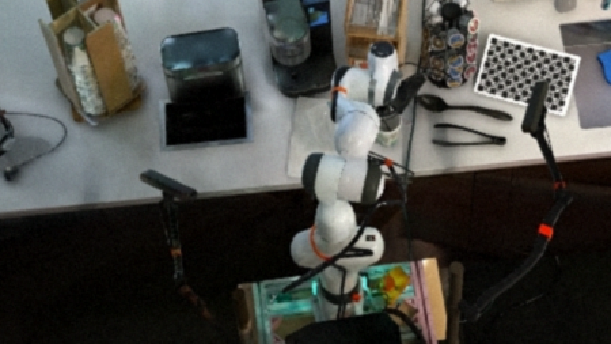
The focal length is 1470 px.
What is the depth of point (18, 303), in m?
5.024
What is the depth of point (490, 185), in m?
4.672
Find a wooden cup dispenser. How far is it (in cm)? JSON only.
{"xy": [110, 63], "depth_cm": 440.0}
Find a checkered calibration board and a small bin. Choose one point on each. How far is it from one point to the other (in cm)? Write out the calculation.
Checkered calibration board: pixel (513, 65), depth: about 466.2 cm
Small bin: pixel (202, 57), depth: about 446.9 cm
Difference across the image: about 96.4 cm
Depth difference = 466.2 - 446.9 = 19.3 cm
Straight-line distance = sqrt(difference across the image^2 + depth difference^2) = sqrt(96.4^2 + 19.3^2) = 98.3 cm
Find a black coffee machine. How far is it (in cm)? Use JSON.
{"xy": [291, 30], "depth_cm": 440.0}
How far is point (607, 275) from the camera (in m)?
5.229
